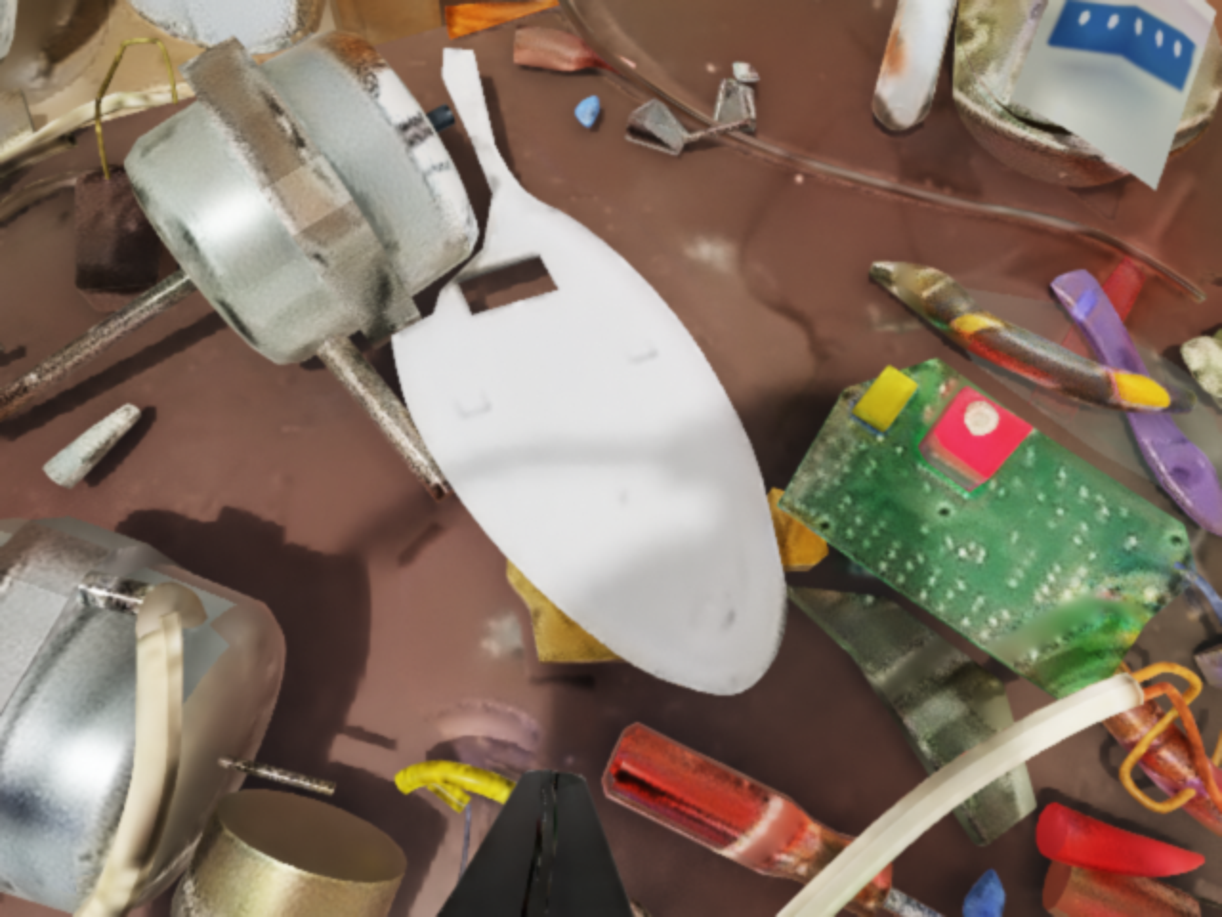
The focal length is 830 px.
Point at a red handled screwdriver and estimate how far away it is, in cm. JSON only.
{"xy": [642, 782], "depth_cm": 23.1}
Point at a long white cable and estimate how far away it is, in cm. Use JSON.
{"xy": [875, 858], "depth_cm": 19.1}
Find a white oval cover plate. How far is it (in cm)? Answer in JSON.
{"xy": [547, 447], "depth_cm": 25.9}
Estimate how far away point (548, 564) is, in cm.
24.4
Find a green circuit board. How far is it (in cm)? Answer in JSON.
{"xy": [932, 436], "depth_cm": 26.4}
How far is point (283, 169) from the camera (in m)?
0.23
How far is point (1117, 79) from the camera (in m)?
0.31
